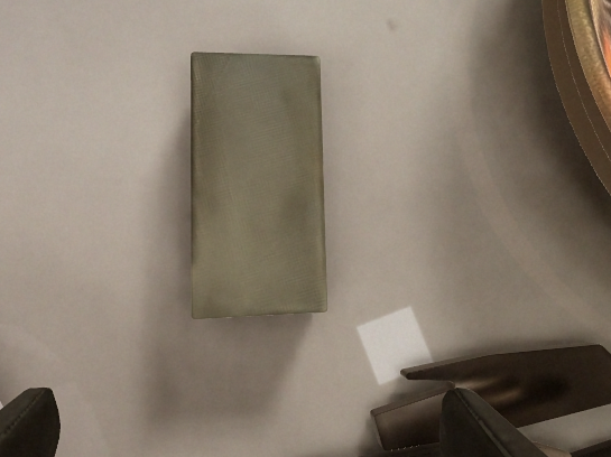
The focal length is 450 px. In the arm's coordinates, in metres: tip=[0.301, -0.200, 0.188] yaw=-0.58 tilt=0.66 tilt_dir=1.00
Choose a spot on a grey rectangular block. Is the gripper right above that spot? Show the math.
Grey rectangular block: at (247, 158)
Going straight down, the gripper lands at: (252, 344)
Offset right in the image: about -0.003 m
Offset up in the image: about 0.074 m
Image right, in the arm's axes = (cos(yaw), sin(yaw)) = (cos(-0.58), sin(-0.58)) = (0.836, -0.548)
Image up, in the arm's axes = (-sin(yaw), cos(yaw)) = (0.548, 0.836)
Move = offset right * image right + offset up * image up = -0.003 * (0.836, -0.548) + 0.074 * (0.548, 0.836) = (0.038, 0.064) m
Target = tip + move = (0.301, -0.200) + (0.038, 0.064) = (0.339, -0.136) m
Distance to move = sqrt(0.038^2 + 0.064^2) = 0.074 m
Lined up (within 0.02 m)? 0.074 >= 0.02, so no
